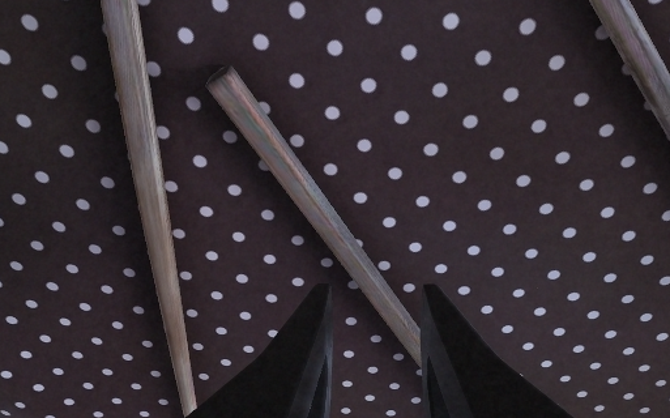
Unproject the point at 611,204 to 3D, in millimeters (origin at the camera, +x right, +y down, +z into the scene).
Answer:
(78, -1, 153)

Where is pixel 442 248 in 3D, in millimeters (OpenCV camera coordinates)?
(32, 12, 165)

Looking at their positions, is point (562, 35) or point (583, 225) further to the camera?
point (583, 225)

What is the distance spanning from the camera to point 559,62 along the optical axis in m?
0.130

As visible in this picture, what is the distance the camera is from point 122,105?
0.135 metres

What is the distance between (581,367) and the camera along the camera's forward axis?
19.4 centimetres

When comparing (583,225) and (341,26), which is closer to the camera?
(341,26)

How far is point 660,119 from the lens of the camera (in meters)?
0.131

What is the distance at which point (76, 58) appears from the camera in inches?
5.42

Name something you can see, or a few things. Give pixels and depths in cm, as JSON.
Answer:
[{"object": "wooden chopstick", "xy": [634, 33], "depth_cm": 11.9}]

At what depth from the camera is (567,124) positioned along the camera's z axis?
0.139 meters

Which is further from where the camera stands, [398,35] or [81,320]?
[81,320]

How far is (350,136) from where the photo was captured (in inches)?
5.68

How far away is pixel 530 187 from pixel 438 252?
3.3cm

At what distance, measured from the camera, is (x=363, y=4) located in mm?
125

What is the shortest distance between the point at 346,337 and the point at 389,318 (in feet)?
0.075

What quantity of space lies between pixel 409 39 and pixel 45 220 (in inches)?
4.57

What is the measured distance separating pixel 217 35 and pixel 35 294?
11.0 centimetres
